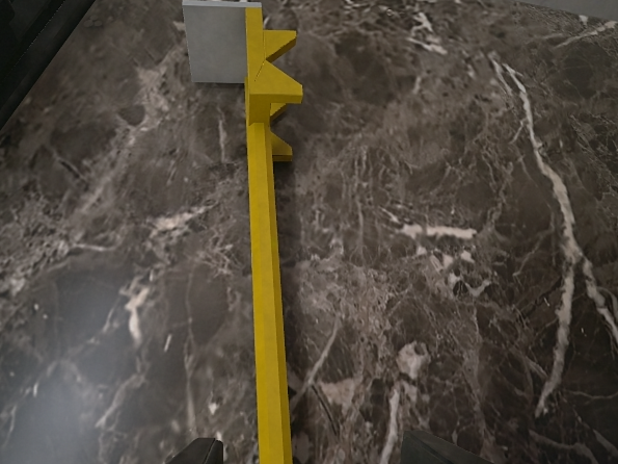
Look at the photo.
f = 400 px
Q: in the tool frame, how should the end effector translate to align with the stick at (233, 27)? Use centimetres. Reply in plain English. Shift 2.7 centimetres to the left and 13.7 centimetres up.
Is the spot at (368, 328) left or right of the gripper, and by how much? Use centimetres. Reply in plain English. 3.7 centimetres to the right, approximately.
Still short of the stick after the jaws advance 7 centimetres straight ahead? Yes
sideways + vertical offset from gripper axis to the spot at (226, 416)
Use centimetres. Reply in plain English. The in-plane displacement from the gripper axis to the spot at (226, 416) amounts to 2.5 centimetres to the left and 3.1 centimetres down.
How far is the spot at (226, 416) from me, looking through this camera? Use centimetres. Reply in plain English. Somewhere near 16.0 centimetres.
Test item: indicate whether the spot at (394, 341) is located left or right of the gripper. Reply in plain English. Right.
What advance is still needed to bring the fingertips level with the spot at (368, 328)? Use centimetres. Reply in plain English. About 9.4 centimetres.
